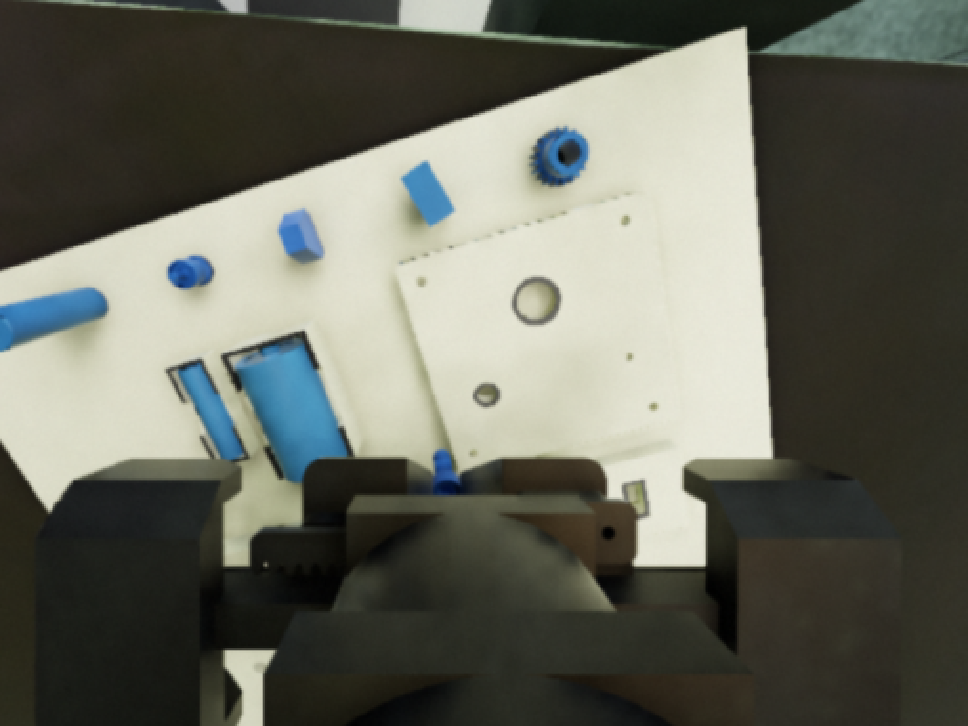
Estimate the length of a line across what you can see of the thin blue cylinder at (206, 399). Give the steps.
Actual span ≈ 5.0 cm
Opposite edges: (189, 365), (236, 458)
Span in the image = sqrt((236 - 189)^2 + (458 - 365)^2) = 104 px
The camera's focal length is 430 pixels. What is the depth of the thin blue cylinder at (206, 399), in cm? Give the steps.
Depth = focal length * actual span / span in the image = 430 * 5.0 / 104 = 20.7 cm
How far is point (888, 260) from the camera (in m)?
0.203
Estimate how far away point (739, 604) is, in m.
0.088
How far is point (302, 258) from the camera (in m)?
0.178
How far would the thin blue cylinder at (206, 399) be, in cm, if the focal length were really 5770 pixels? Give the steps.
Depth = focal length * actual span / span in the image = 5770 * 5.0 / 104 = 277.4 cm
